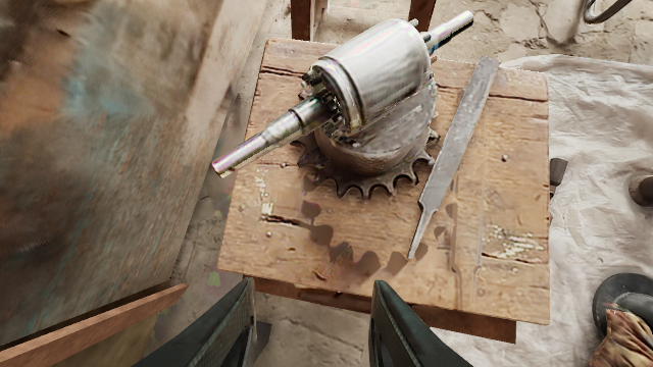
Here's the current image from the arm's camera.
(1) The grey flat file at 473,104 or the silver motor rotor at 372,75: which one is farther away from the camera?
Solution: grey flat file
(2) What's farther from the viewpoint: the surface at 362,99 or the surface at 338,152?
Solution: surface at 338,152
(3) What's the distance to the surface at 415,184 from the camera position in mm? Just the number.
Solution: 257
